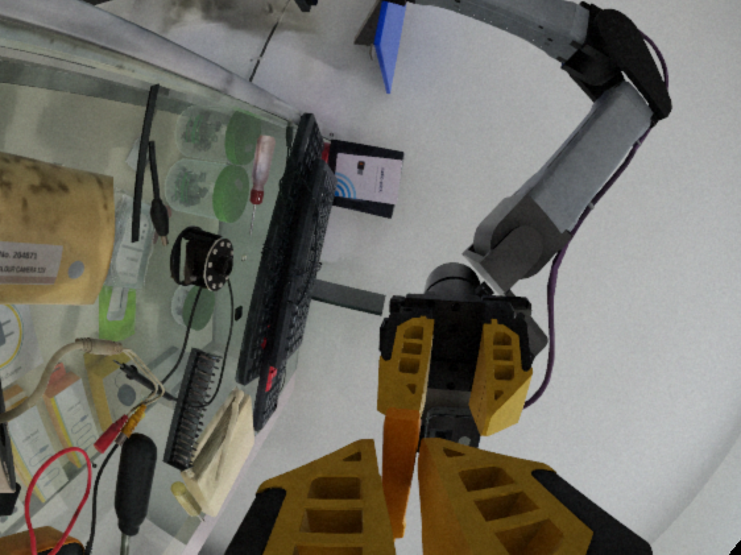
(1) You're looking through the wrist camera. How would you move to aim straight at the black power plug near <162, 222>, in m?
Solution: 0.158 m left, 0.042 m up
(2) Relative to the TCP, is the keyboard near <270, 249> off to the right? Answer yes or no.
Solution: no
(3) whats the distance gripper tips -> the black keyboard near <292, 331>
Report lengths in m.
Solution: approximately 0.442 m
(4) Work out how far the keyboard near <270, 249> is from the camera's viewpoint. Report lengths in m.
Solution: approximately 0.476 m
